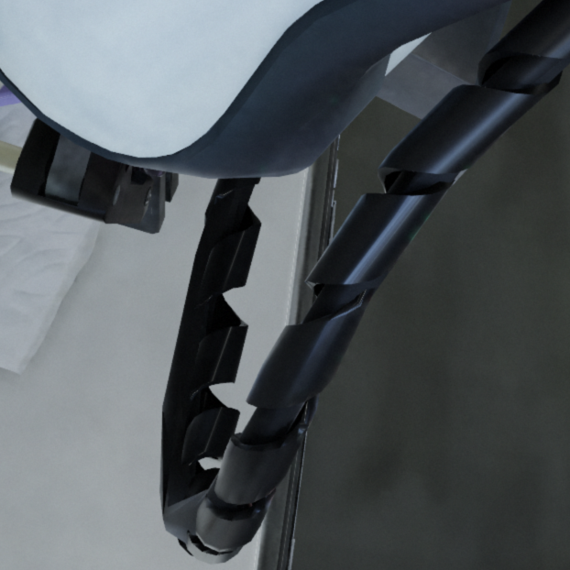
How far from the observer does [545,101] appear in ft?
6.822

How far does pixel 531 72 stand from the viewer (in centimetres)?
41.9

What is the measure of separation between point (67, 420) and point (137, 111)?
0.424 meters

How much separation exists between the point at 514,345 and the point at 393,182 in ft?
5.011

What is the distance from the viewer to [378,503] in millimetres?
1875

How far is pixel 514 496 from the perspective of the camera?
188.6cm

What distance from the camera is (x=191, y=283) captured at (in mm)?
586

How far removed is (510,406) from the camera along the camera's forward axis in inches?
75.81

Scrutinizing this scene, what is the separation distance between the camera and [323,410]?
191.3 cm

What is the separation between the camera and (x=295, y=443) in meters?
0.458

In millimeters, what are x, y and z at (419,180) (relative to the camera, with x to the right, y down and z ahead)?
(21, -17, 427)

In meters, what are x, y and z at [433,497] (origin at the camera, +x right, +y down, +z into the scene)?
(0.104, 0.148, 1.881)

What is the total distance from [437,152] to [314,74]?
4.5 cm

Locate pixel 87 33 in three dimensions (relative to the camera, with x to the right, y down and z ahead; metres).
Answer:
(-0.035, -0.044, 0.472)

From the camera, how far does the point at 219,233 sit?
23.29 inches

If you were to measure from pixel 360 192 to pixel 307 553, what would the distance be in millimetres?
308
